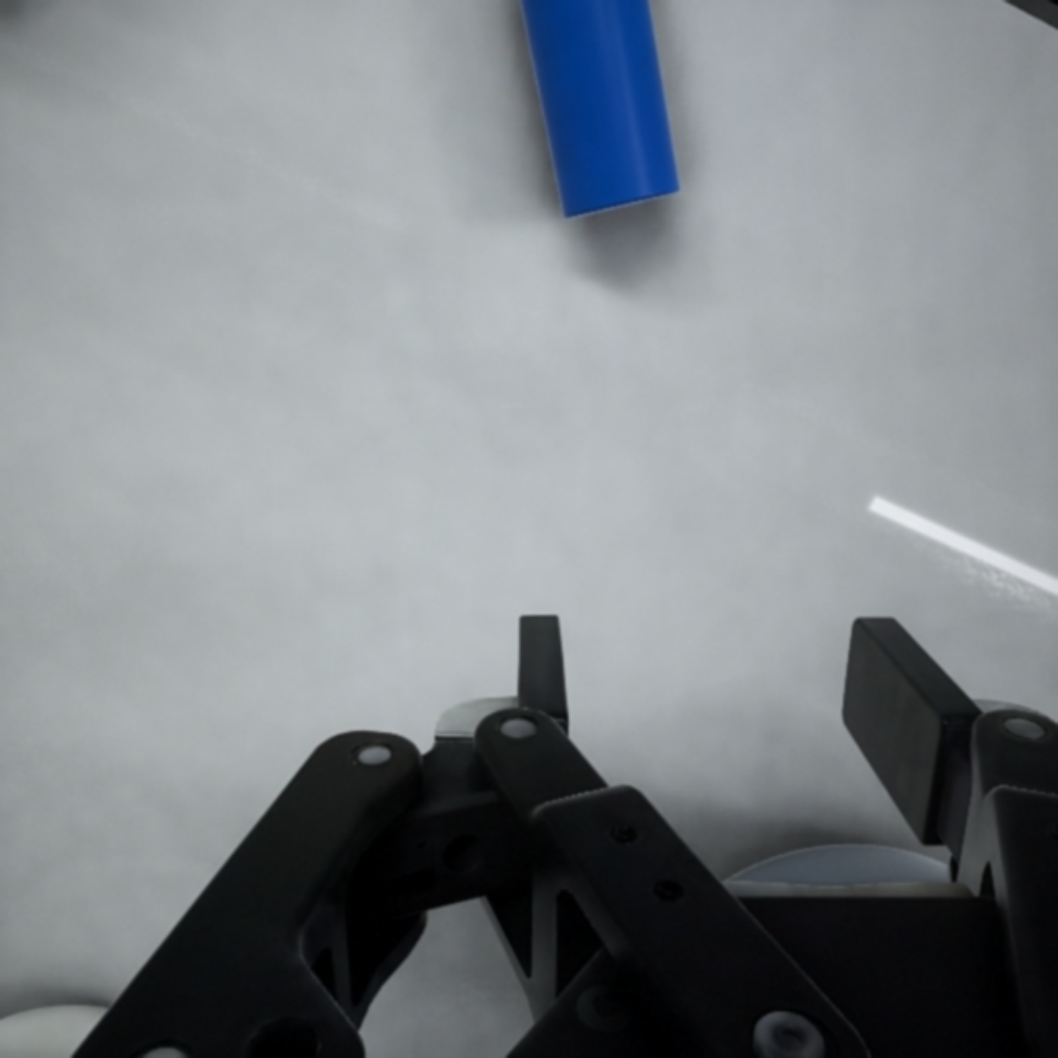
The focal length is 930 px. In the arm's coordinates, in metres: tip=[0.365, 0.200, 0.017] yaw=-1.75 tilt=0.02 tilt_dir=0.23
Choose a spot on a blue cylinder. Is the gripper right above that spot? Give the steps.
Blue cylinder: at (622, 76)
Going straight down, the gripper lands at: (636, 509)
Gap right in the image ≈ -0.012 m
Gap up in the image ≈ 0.110 m
Image right, in the arm's axes = (cos(yaw), sin(yaw)) = (cos(-1.75), sin(-1.75)) = (-0.178, -0.984)
Image up, in the arm's axes = (-sin(yaw), cos(yaw)) = (0.984, -0.178)
Move = gap right × image right + gap up × image up = -0.012 × (-0.178, -0.984) + 0.110 × (0.984, -0.178) = (0.110, -0.008) m
New position = tip + move = (0.365, 0.200) + (0.110, -0.008) = (0.475, 0.192) m
Distance to move = √(0.110² + (-0.008)²) = 0.110 m
Lined up (within 0.02 m)? 0.110 ≥ 0.02, so no
